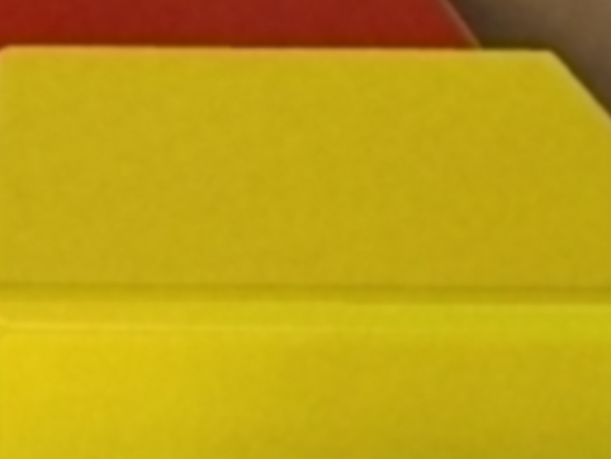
the spot at pixel (178, 242) distance to camera:
60 mm
closer to viewer the spot at pixel (513, 46) vs the spot at pixel (24, 211):
the spot at pixel (24, 211)
line length the spot at pixel (513, 46) to the spot at pixel (249, 211):
60 mm
the spot at pixel (249, 211) z distance from camera:
63 mm
depth reading for the spot at pixel (414, 161):
69 mm
the spot at pixel (444, 6) depth:
94 mm
viewer distance to the spot at pixel (191, 54):
80 mm
the spot at pixel (414, 161) ↔ the spot at pixel (178, 242) distance:
13 mm
